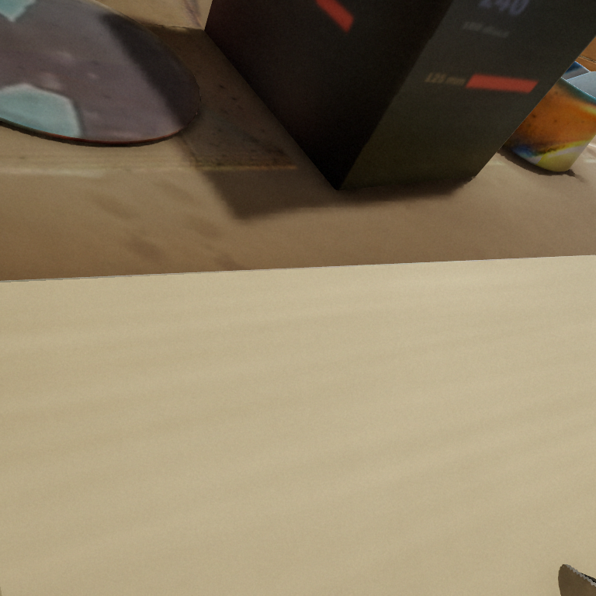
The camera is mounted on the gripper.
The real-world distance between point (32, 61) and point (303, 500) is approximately 20.9 centimeters.
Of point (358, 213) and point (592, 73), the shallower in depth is point (358, 213).
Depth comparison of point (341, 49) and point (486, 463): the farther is point (341, 49).
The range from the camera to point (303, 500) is 11.6 centimeters.
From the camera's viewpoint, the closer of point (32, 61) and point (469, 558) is point (469, 558).
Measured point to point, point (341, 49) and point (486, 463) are 18.2 centimeters apart.
